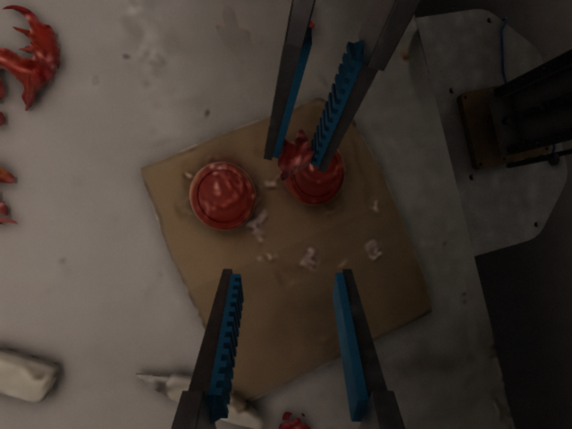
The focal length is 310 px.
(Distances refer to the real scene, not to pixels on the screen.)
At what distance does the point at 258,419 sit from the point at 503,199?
2.383ft

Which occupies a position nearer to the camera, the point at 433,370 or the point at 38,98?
the point at 38,98

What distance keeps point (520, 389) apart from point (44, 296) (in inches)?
59.57

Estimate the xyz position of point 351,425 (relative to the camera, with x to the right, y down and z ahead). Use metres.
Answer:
(0.045, 0.145, 0.211)

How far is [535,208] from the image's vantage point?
70.0cm

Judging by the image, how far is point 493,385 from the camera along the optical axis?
0.228 metres

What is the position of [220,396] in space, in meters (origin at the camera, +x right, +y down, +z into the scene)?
(-0.019, 0.052, 0.088)

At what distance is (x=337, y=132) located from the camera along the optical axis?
0.122 m

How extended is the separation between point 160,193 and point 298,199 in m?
0.086

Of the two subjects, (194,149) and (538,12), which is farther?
(538,12)

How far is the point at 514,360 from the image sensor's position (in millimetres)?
1136

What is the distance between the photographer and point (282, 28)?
0.211 metres

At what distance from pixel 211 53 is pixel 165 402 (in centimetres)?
22.6

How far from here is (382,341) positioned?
0.216 metres

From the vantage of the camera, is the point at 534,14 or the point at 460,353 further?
the point at 534,14

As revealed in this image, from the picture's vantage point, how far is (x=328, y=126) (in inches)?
4.76

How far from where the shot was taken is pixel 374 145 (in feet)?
0.718
